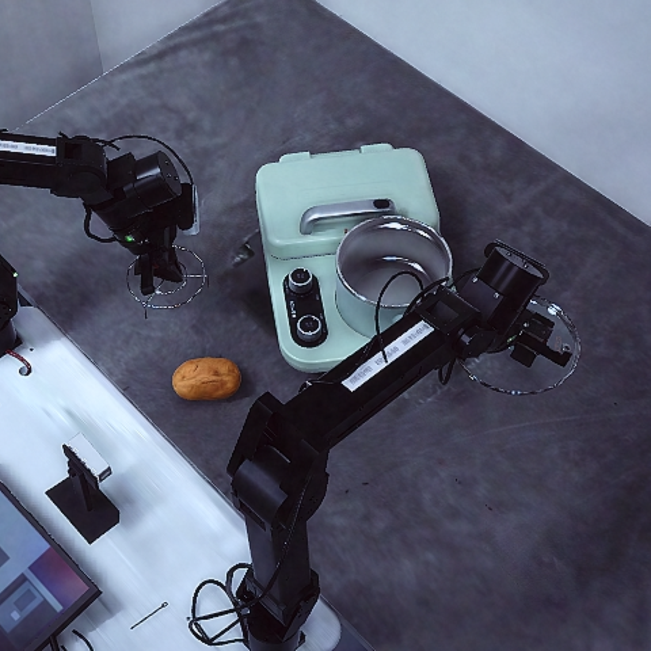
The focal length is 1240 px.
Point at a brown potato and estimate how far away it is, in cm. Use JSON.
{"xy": [200, 375], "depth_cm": 171.5}
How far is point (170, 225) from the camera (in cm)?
161.1
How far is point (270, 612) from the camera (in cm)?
145.0
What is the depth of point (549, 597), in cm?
155.2
